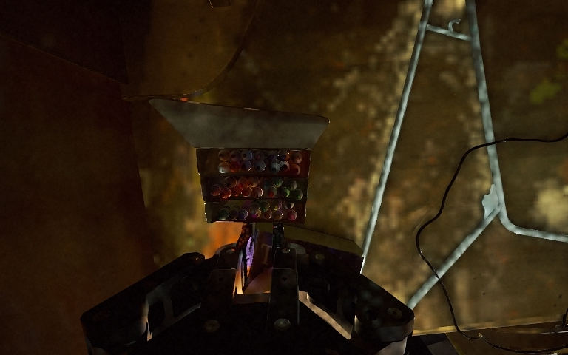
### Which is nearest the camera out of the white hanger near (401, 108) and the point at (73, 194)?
The point at (73, 194).

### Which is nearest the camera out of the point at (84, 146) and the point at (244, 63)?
The point at (84, 146).

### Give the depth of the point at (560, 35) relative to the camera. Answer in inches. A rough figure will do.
~12 in.

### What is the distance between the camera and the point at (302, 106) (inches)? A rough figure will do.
~12 in.

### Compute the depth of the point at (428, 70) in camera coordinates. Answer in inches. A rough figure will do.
~12 in.

